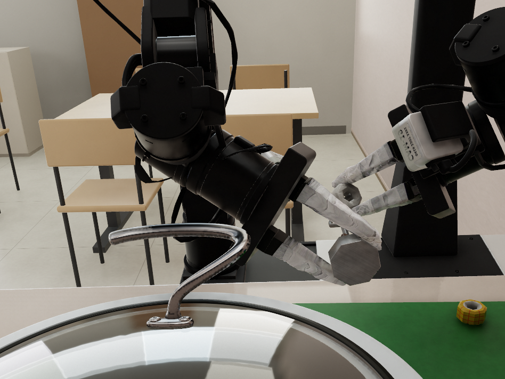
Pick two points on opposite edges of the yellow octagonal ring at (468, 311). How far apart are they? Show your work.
True size ≈ 2.9 cm
Endpoints: (457, 310), (485, 314)
Size in pixels = sqrt((485 - 457)^2 + (314 - 310)^2) = 28 px
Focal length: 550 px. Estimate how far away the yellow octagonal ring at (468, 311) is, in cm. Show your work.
Depth = focal length * true size / size in pixels = 550 * 2.9 / 28 = 57.0 cm
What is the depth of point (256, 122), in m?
2.231
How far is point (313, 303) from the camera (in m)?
0.660
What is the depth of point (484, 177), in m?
2.037
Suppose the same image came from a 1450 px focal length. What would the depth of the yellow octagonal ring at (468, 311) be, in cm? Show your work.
Depth = focal length * true size / size in pixels = 1450 * 2.9 / 28 = 150.2 cm
